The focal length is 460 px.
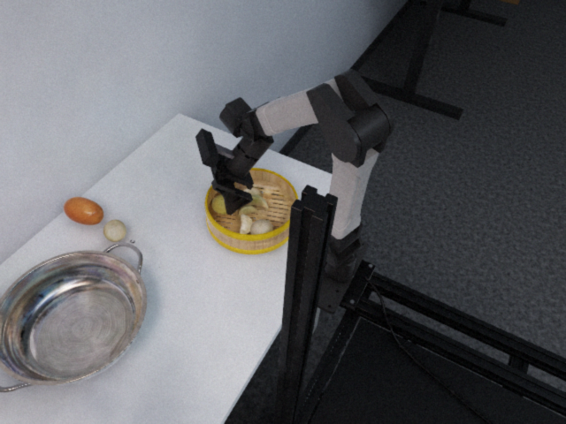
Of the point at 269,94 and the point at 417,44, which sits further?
the point at 417,44

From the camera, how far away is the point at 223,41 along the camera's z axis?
145.2 cm

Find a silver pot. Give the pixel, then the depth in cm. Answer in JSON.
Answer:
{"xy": [108, 295], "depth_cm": 96.3}

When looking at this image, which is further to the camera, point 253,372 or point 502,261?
point 502,261

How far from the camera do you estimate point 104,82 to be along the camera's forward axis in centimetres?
107.7

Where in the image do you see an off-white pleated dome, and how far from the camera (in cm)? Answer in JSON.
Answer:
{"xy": [267, 225], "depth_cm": 102.0}

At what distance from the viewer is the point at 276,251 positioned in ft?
3.469

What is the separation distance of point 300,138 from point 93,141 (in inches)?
57.49

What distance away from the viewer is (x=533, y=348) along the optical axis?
0.917 metres

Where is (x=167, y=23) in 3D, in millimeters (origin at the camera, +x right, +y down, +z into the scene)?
(-298, -488, 1190)

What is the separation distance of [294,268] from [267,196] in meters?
0.699

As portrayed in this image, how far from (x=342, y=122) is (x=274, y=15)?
1.176m

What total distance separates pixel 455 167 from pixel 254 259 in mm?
1676

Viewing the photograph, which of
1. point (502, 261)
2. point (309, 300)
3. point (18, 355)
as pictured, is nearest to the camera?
point (309, 300)

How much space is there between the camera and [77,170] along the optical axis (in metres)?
1.109

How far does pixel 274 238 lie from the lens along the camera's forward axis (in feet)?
3.380

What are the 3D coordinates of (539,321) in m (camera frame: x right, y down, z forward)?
(1.010, 0.429, 1.810)

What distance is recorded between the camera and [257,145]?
94.6 cm

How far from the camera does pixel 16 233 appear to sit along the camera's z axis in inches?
40.15
